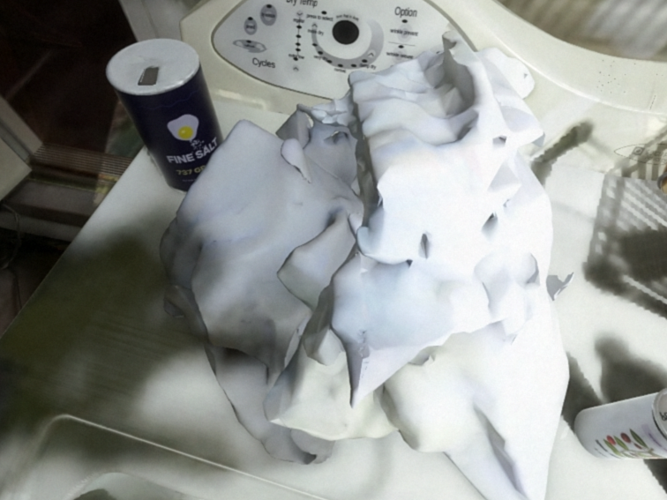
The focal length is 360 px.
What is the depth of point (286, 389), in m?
0.287
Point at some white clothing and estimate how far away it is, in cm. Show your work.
Pixel: (486, 362)
Opposite edges: (406, 443), (472, 50)
Size in pixels = sqrt((472 - 406)**2 + (443 - 50)**2) = 399 px
True size ~ 30.4 cm
Depth = focal length * true size / size in pixels = 360 * 30.4 / 399 = 27.4 cm
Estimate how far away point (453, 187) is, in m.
0.263
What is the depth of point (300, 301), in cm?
33.2
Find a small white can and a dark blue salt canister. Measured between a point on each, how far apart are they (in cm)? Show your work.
Small white can: pixel (630, 430), depth ~ 25.3 cm
Dark blue salt canister: pixel (147, 79), depth ~ 32.5 cm
Gap across the image ~ 47.3 cm
Depth gap = 32.5 - 25.3 = 7.2 cm
Total distance = sqrt(gap across the image**2 + depth gap**2) = sqrt(47.3**2 + 7.2**2) = 47.8 cm
